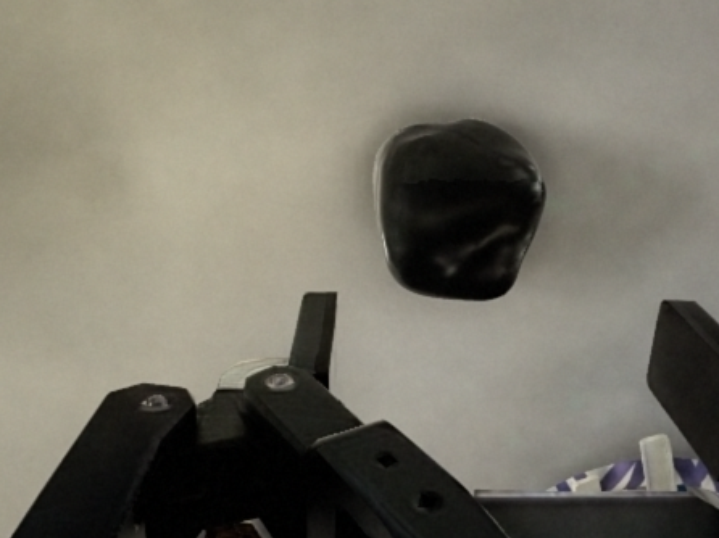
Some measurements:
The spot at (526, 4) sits 24.1 centimetres from the camera.
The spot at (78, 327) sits 28.7 centimetres from the camera.
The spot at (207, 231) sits 27.2 centimetres from the camera.
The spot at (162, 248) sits 27.4 centimetres from the camera.
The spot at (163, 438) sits 10.3 centimetres from the camera.
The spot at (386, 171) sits 22.8 centimetres from the camera.
